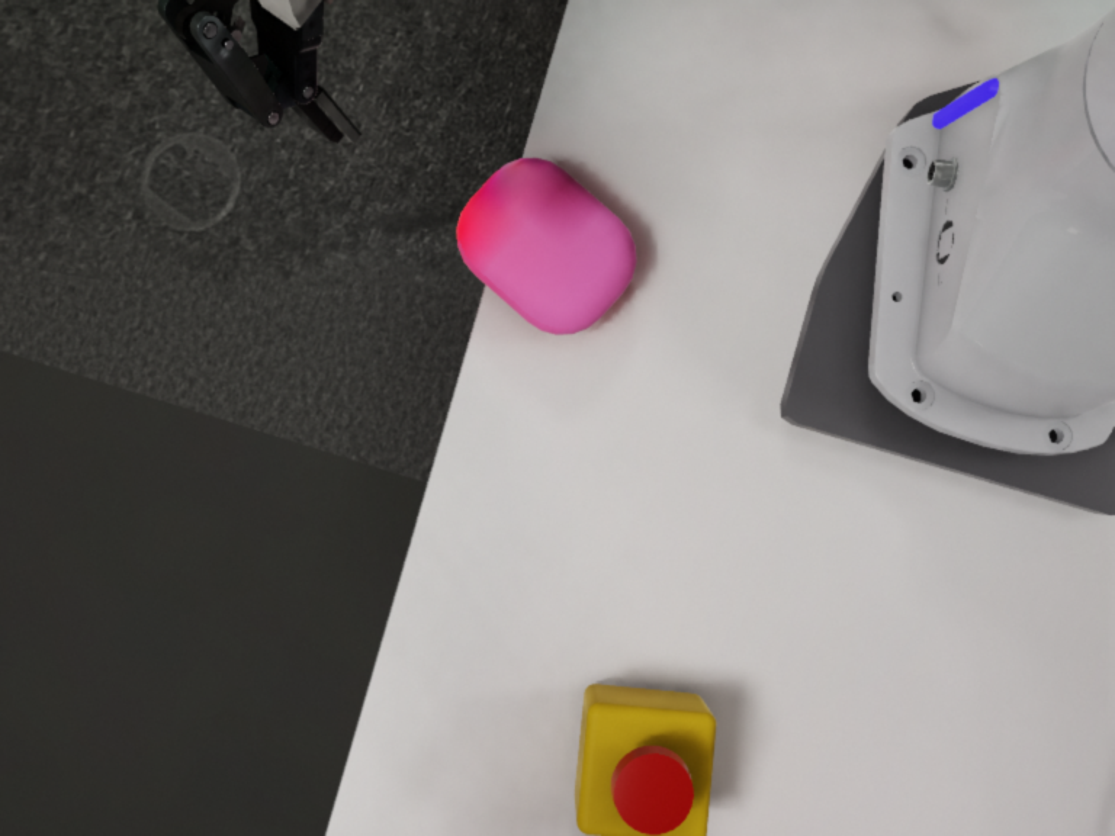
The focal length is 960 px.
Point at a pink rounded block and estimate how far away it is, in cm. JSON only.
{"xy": [564, 292], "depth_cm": 54.1}
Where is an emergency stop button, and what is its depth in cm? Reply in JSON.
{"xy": [649, 793], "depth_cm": 48.0}
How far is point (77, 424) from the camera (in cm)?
132.0
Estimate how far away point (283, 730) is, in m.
1.302
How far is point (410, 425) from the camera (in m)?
1.325
